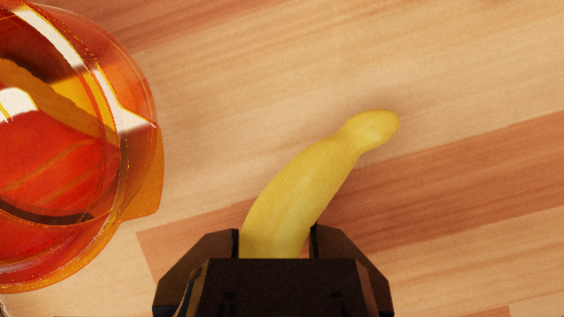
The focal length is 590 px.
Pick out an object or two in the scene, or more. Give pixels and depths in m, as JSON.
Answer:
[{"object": "yellow banana", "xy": [276, 227], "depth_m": 0.153}]

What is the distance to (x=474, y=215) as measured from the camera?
0.634 ft

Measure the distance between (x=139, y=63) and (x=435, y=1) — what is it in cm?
9.5

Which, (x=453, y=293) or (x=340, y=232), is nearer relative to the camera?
(x=340, y=232)

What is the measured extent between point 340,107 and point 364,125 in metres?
0.037

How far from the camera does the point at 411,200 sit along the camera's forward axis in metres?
0.194

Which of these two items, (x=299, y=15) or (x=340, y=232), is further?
(x=299, y=15)

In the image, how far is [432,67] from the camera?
0.599 feet

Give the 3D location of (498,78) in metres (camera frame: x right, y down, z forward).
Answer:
(0.067, -0.025, 0.181)

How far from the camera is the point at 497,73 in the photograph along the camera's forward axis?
0.181 metres

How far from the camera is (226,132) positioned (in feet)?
0.636

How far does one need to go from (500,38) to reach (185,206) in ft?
0.377

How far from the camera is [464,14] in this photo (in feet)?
0.582

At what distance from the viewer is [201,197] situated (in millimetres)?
201

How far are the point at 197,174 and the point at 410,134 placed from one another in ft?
0.235

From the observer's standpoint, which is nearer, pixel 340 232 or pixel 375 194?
pixel 340 232

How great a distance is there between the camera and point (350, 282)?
9.2 cm

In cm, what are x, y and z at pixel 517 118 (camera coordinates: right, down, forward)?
(7.3, -1.3, 18.4)
